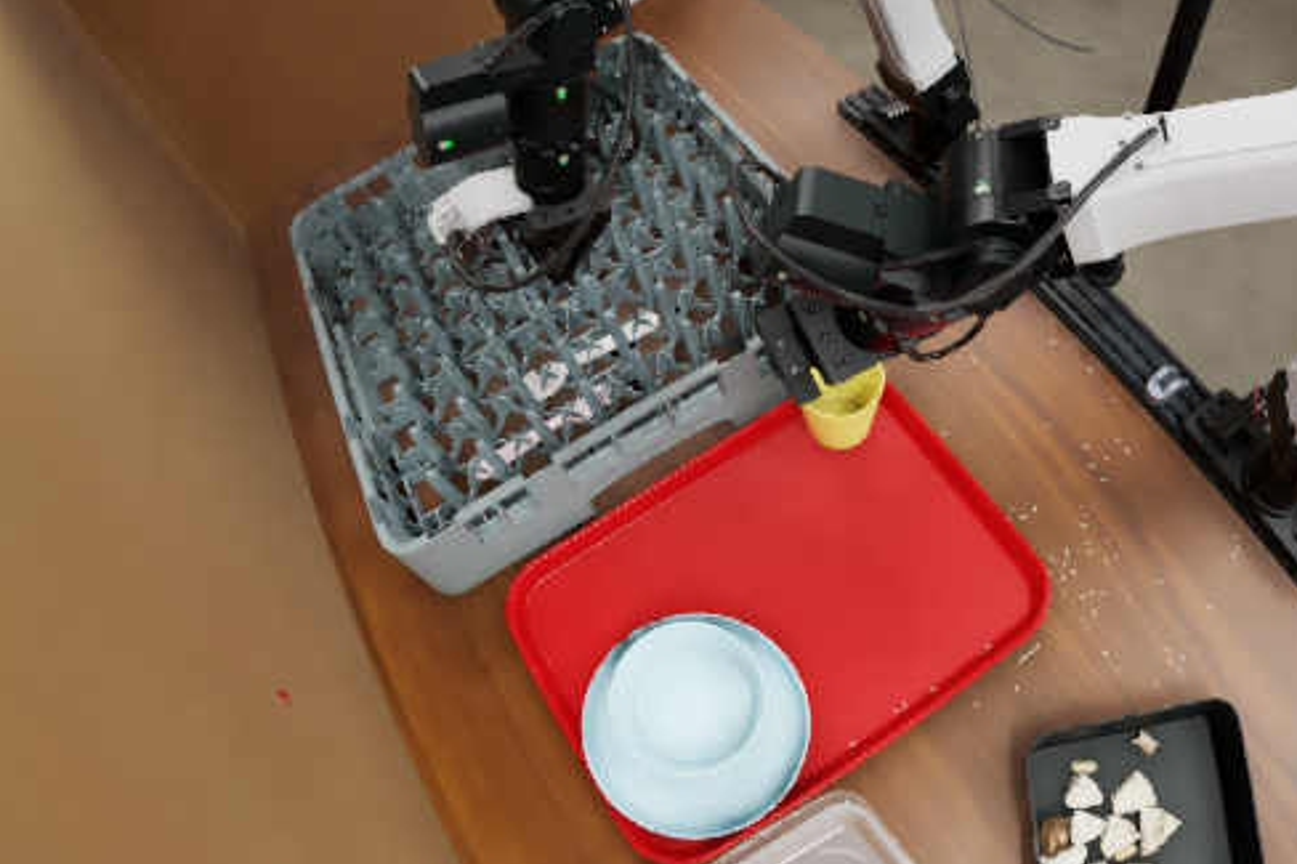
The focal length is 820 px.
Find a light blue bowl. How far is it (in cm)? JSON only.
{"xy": [695, 671], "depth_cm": 63.6}
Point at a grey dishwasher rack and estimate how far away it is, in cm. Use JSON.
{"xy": [665, 416], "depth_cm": 70.5}
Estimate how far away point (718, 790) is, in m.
0.61
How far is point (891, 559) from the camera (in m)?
0.69
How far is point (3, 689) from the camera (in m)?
0.25
